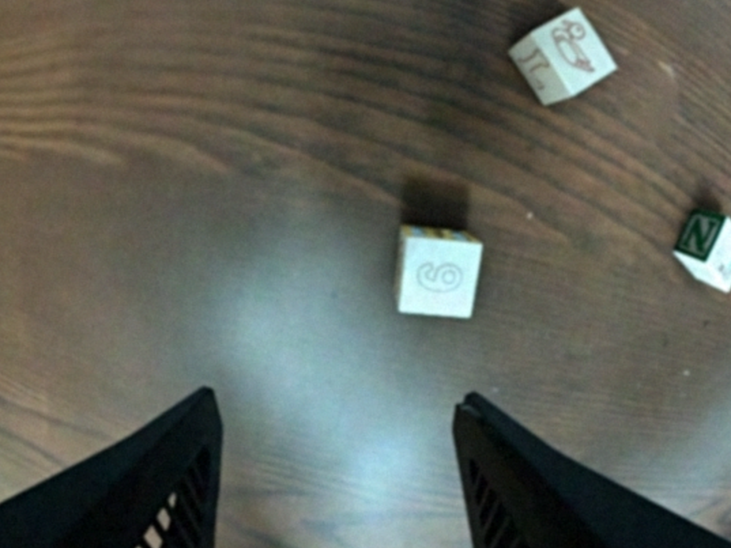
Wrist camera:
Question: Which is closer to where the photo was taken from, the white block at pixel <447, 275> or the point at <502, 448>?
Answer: The closer one is the point at <502, 448>.

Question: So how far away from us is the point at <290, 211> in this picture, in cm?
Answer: 17.2 cm or so.

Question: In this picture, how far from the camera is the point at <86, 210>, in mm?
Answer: About 170 mm.

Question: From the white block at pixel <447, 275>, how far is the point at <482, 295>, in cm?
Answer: Estimated: 4.2 cm.

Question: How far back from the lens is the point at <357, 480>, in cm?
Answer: About 21.2 cm from the camera.

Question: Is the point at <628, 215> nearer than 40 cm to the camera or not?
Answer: yes

